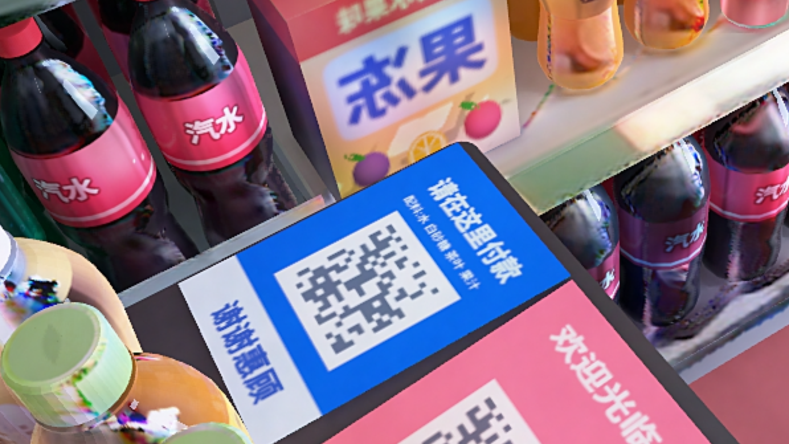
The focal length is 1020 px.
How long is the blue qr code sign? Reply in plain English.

Roughly 7.2 inches at its longest.

